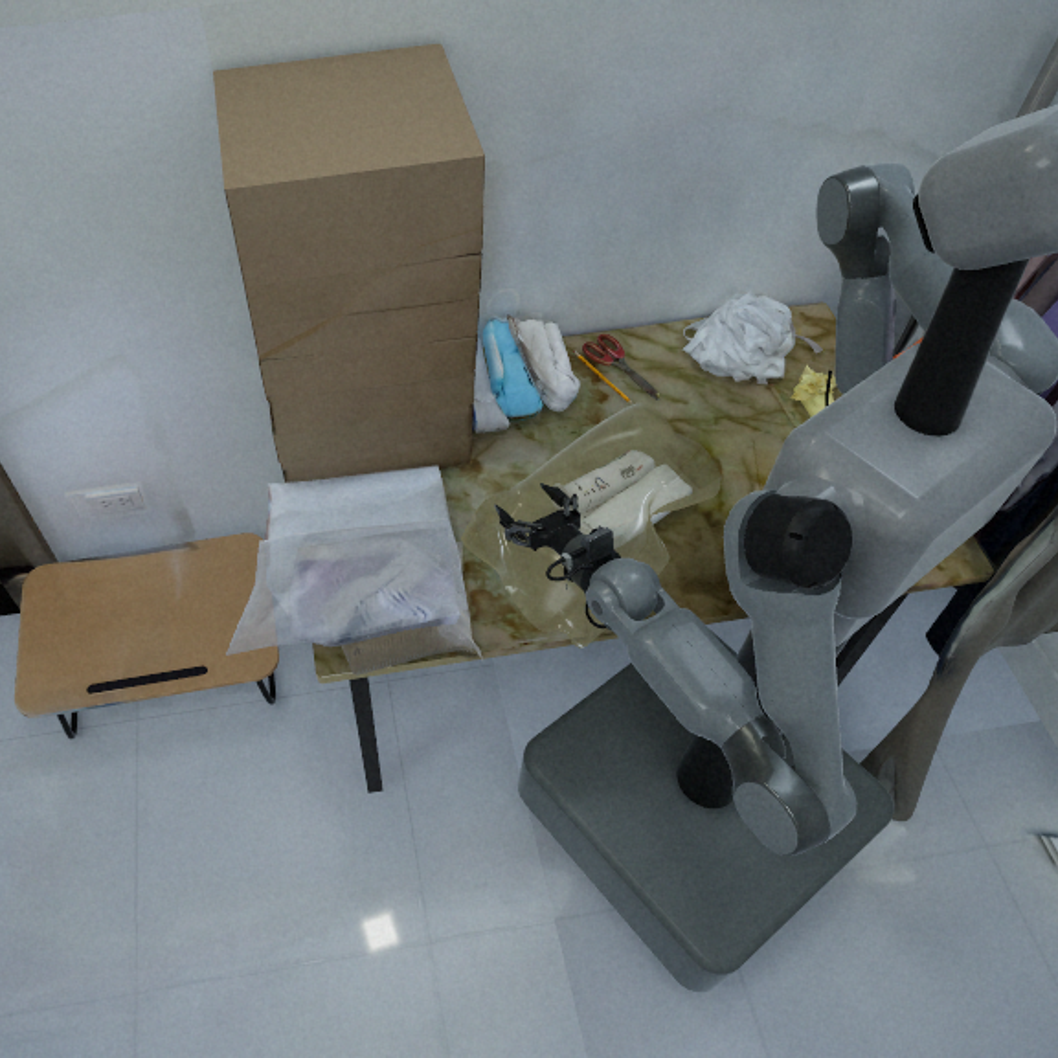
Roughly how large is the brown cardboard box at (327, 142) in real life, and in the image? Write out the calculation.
Real size ≈ 36.2 cm
Opposite edges: (220, 156), (472, 124)
Size in the image = √((472 - 220)² + (156 - 124)²) = 254 px
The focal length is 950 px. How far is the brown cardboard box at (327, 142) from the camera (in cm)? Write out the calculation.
Depth = focal length · real size / size in the image = 950 · 36.2 / 254 = 135.4 cm
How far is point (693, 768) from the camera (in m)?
1.895
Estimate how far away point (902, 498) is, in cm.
103.2
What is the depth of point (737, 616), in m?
1.653
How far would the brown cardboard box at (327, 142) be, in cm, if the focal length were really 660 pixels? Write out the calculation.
Depth = focal length · real size / size in the image = 660 · 36.2 / 254 = 94.1 cm
